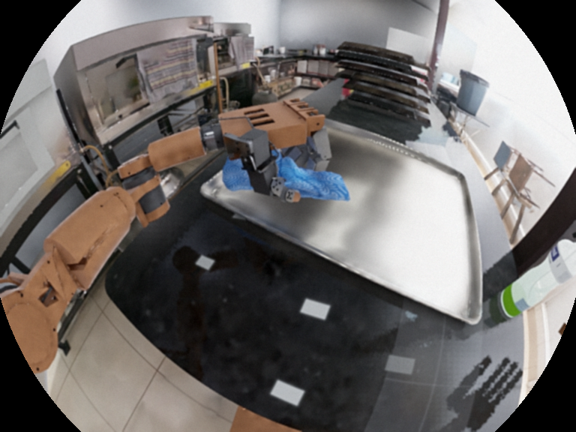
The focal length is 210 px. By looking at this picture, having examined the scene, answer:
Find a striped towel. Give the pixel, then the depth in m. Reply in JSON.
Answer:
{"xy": [158, 71], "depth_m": 0.797}

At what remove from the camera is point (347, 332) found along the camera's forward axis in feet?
0.904

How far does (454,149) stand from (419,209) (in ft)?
2.140

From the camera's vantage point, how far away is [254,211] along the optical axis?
1.436 feet

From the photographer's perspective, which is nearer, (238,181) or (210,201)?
(238,181)

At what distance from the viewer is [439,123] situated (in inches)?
39.71

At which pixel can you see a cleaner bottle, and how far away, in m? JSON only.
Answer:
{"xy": [506, 292], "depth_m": 0.257}

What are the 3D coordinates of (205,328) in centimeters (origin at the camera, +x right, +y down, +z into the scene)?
(-13.0, 17.6, 27.3)

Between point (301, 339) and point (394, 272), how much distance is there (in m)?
0.209

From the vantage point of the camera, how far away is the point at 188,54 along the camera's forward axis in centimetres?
91.0

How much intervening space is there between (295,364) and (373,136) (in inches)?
29.00

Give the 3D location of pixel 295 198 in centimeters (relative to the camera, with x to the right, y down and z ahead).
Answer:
(1.4, -3.1, 36.0)

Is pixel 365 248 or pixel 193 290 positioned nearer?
pixel 193 290

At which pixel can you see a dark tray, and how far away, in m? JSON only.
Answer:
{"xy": [394, 104], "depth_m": 0.910}

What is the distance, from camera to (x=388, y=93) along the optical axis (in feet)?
2.883

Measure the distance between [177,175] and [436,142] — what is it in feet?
6.039

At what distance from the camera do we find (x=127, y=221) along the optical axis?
0.689 ft

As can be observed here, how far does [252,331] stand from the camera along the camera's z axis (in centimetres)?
27.7

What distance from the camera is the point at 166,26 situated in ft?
2.413

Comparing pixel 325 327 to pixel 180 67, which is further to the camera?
pixel 180 67
